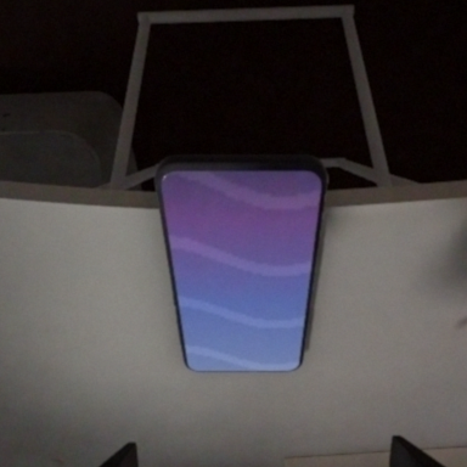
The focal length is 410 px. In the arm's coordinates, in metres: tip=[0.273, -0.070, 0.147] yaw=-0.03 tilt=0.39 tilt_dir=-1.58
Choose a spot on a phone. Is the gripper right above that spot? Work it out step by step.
Phone: pixel (221, 259)
Spot straight below the gripper: (258, 298)
Gap right in the image ≈ -0.017 m
Gap up in the image ≈ 0.026 m
Image right, in the arm's axes = (cos(yaw), sin(yaw)) = (cos(-0.03), sin(-0.03)) = (1.000, -0.030)
Image up, in the arm's axes = (-sin(yaw), cos(yaw)) = (0.030, 1.000)
Move = gap right * image right + gap up * image up = -0.017 * (1.000, -0.030) + 0.026 * (0.030, 1.000) = (-0.016, 0.027) m
New position = tip + move = (0.273, -0.070) + (-0.016, 0.027) = (0.257, -0.043) m
Length of the move = sqrt((-0.016)^2 + 0.027^2) = 0.031 m
Lined up (within 0.02 m)? 0.031 >= 0.02, so no
